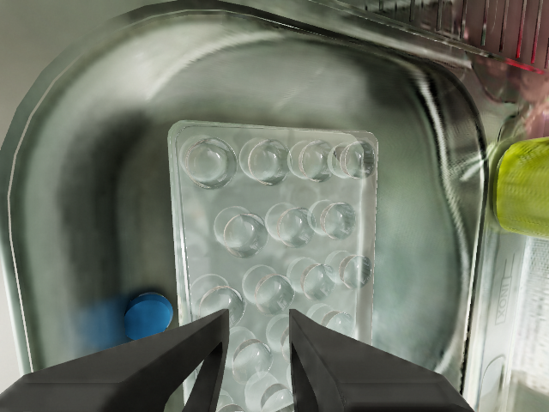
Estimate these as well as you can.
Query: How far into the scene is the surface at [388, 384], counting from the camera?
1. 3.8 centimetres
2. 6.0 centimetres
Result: 1.
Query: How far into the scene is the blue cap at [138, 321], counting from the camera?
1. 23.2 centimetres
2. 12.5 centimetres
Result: 1.
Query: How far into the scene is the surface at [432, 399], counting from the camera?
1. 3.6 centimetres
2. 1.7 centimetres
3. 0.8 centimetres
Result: 1.
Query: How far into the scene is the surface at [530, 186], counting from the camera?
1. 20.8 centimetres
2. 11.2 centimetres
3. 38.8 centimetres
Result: 1.
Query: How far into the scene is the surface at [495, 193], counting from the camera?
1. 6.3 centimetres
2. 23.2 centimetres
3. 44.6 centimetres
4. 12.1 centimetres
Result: 2.
